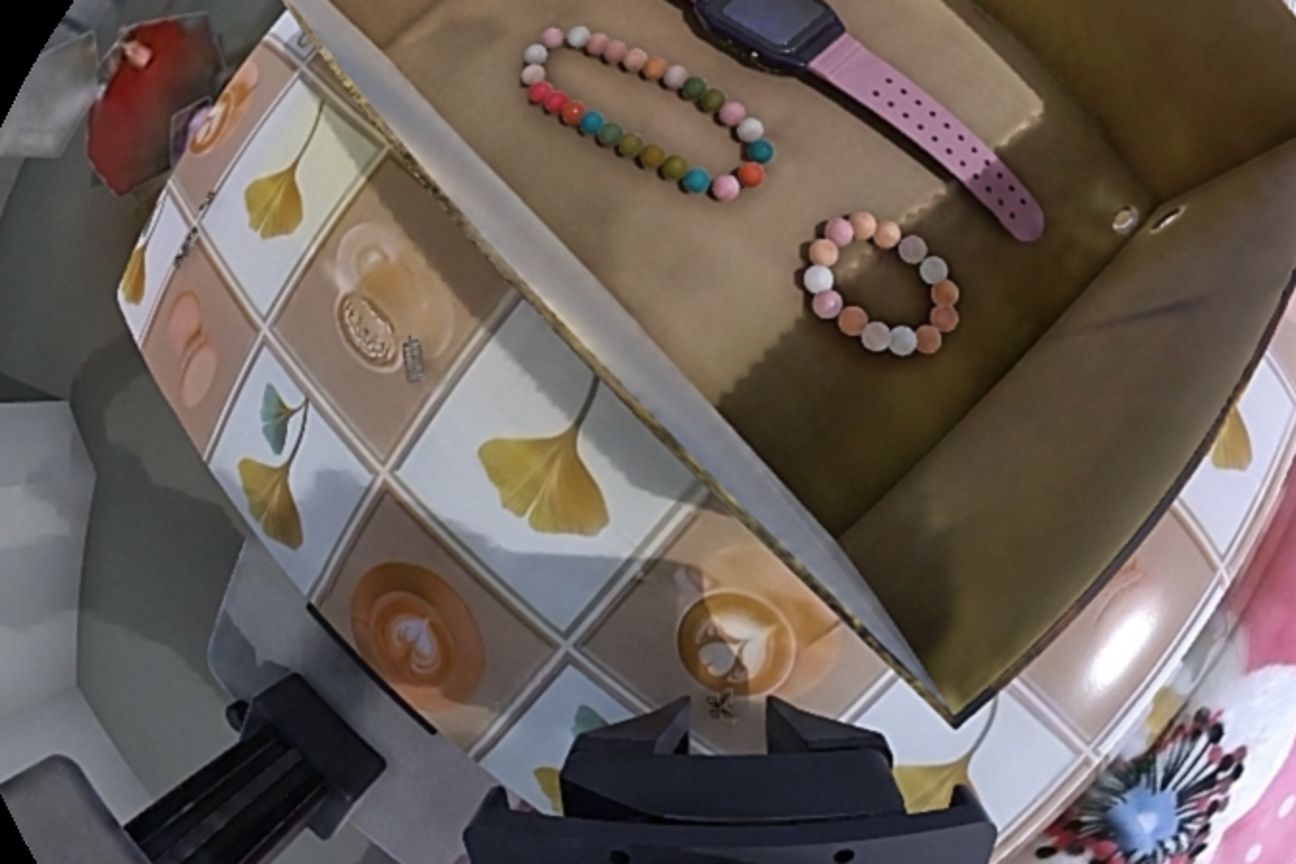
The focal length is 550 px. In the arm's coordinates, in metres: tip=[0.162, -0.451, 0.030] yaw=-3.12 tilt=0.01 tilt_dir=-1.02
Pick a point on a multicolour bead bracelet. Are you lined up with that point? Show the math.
Multicolour bead bracelet: pixel (602, 45)
Where the gripper would land: (728, 692)
Gap right in the image ≈ -0.048 m
Gap up in the image ≈ 0.252 m
Image right, in the arm's axes = (cos(yaw), sin(yaw)) = (cos(-3.12), sin(-3.12)) = (-1.000, -0.022)
Image up, in the arm's axes = (-sin(yaw), cos(yaw)) = (0.022, -1.000)
Move = gap right · image right + gap up · image up = -0.048 · (-1.000, -0.022) + 0.252 · (0.022, -1.000) = (0.054, -0.251) m
New position = tip + move = (0.162, -0.451) + (0.054, -0.251) = (0.216, -0.702) m
Length of the move = √(0.054² + (-0.251)²) = 0.257 m
Lined up (within 0.02 m)? 0.257 ≥ 0.02, so no
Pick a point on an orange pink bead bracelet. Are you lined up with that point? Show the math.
Orange pink bead bracelet: pixel (940, 294)
Where the gripper would land: (728, 692)
Gap right in the image ≈ 0.074 m
Gap up in the image ≈ 0.146 m
Image right, in the arm's axes = (cos(yaw), sin(yaw)) = (cos(-3.12), sin(-3.12)) = (-1.000, -0.022)
Image up, in the arm's axes = (-sin(yaw), cos(yaw)) = (0.022, -1.000)
Move = gap right · image right + gap up · image up = 0.074 · (-1.000, -0.022) + 0.146 · (0.022, -1.000) = (-0.071, -0.148) m
New position = tip + move = (0.162, -0.451) + (-0.071, -0.148) = (0.091, -0.599) m
Length of the move = √((-0.071)² + (-0.148)²) = 0.164 m
Lined up (within 0.02 m)? 0.164 ≥ 0.02, so no
